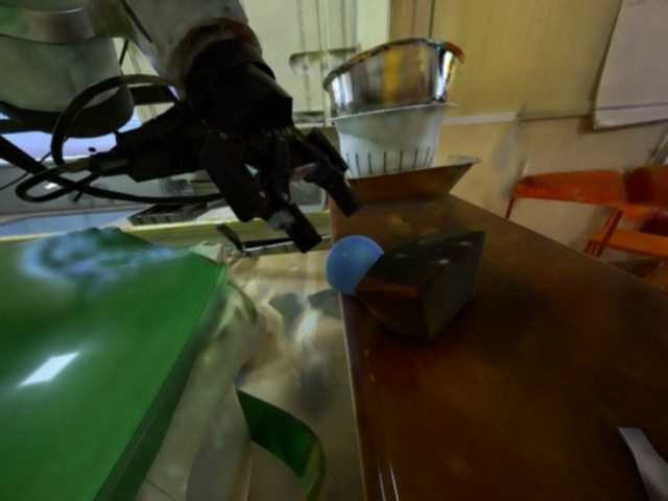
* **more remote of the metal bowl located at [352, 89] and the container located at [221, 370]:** metal bowl
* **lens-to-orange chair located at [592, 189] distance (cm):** 129.0
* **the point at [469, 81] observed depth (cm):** 134.9
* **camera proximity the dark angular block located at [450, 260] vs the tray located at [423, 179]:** dark angular block
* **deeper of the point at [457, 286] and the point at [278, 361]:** point at [278, 361]
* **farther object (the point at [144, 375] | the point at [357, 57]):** point at [357, 57]
